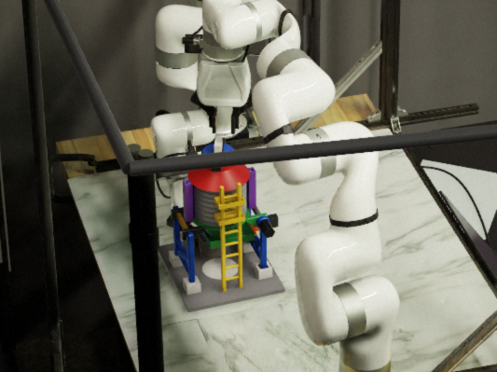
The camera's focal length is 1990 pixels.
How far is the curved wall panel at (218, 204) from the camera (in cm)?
416.4
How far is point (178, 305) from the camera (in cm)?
409.4
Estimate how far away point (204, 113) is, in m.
4.316
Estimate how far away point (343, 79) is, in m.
4.555
